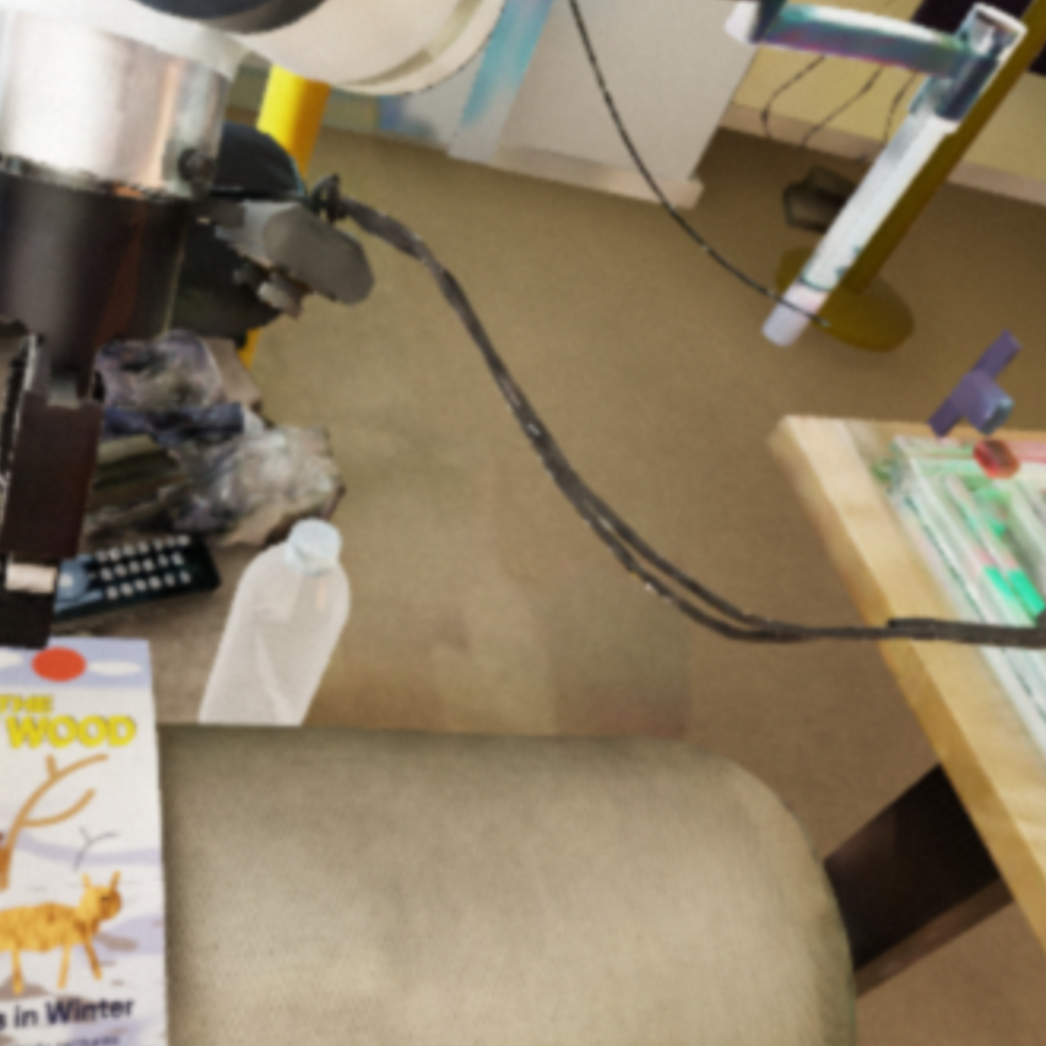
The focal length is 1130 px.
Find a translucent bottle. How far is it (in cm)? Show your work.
Position in the image: (286, 619)
Edges: (225, 626), (329, 661)
Apparent size = √((329 − 225)² + (661 − 626)²) = 110 px
Physical size ≈ 6.2 cm
Distance from the camera = focal length × physical size ÷ apparent size = 1130 × 6.2 ÷ 110 = 63.7 cm
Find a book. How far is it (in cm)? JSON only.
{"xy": [4, 778], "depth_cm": 50.8}
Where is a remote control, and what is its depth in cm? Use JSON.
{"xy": [141, 572], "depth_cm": 75.9}
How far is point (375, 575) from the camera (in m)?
1.704
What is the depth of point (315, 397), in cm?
192.3
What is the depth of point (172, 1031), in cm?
47.1
